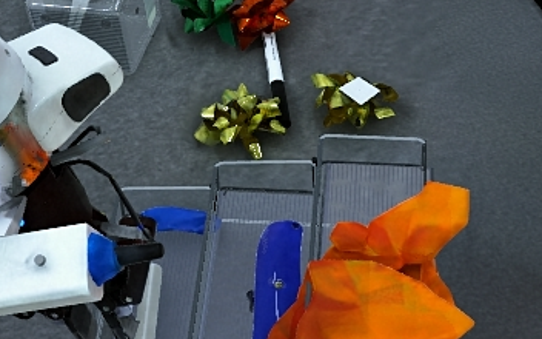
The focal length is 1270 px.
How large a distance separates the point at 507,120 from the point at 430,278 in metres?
0.271

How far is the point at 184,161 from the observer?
1009mm

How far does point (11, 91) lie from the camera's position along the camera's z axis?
66.2 centimetres

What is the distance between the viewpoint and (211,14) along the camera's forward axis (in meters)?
1.098

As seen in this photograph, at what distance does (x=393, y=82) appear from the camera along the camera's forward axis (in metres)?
1.059

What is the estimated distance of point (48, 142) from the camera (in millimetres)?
689

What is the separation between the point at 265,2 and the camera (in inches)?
43.19

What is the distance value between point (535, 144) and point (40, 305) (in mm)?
493

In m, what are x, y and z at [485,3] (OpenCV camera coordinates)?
(0.188, -0.145, 1.118)

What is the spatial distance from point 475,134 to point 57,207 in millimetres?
415

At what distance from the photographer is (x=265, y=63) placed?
3.540ft

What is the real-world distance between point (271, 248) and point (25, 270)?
0.262 m

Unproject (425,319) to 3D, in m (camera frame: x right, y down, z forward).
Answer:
(0.090, 0.088, 0.748)

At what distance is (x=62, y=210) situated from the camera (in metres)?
0.724
